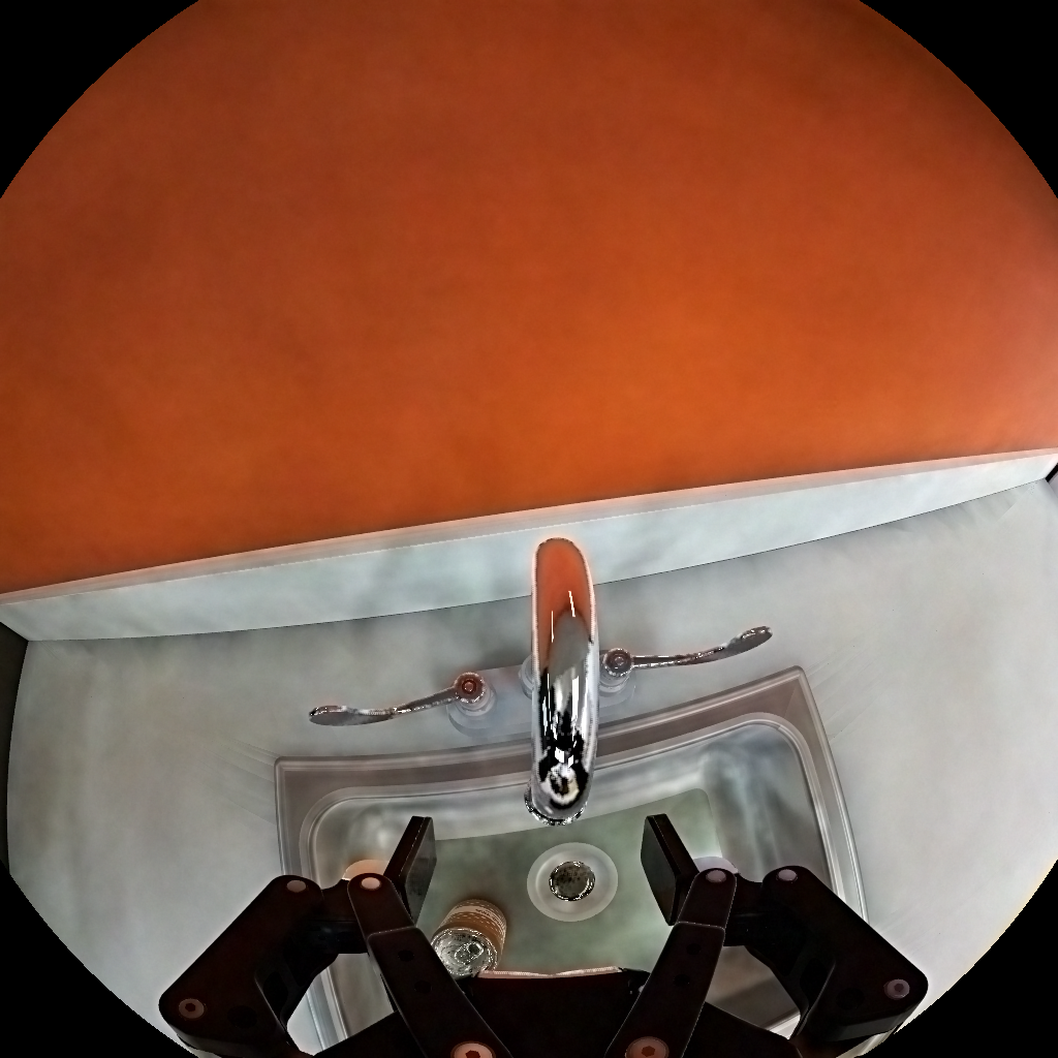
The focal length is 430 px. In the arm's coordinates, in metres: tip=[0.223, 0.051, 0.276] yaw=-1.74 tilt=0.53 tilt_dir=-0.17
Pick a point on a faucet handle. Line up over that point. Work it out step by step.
Faucet handle: pixel (614, 666)
Going straight down, the gripper lands at: (532, 806)
Error right in the image ≈ 0.053 m
Error up in the image ≈ 0.097 m
Image right, in the arm's axes = (cos(yaw), sin(yaw)) = (cos(-1.74), sin(-1.74)) = (-0.168, -0.986)
Image up, in the arm's axes = (-sin(yaw), cos(yaw)) = (0.986, -0.168)
Move = error right × image right + error up × image up = 0.053 × (-0.168, -0.986) + 0.097 × (0.986, -0.168) = (0.087, -0.069) m
New position = tip + move = (0.223, 0.051) + (0.087, -0.069) = (0.310, -0.018) m
Length of the move = √(0.087² + (-0.069)²) = 0.111 m
Lined up to begin with (within 0.02 m)? 0.111 ≥ 0.02, so no
